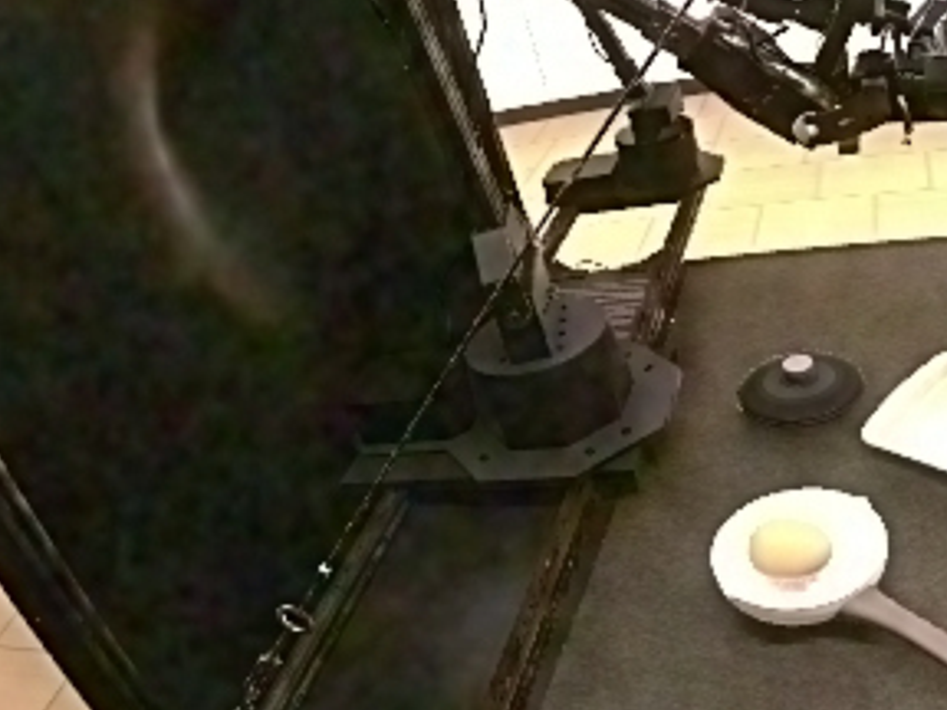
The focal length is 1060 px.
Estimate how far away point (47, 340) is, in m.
0.554
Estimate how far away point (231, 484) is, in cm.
73.0
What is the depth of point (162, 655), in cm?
63.9
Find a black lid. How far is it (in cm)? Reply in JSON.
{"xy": [764, 396], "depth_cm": 87.0}
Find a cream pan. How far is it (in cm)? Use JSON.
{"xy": [846, 520], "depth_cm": 71.7}
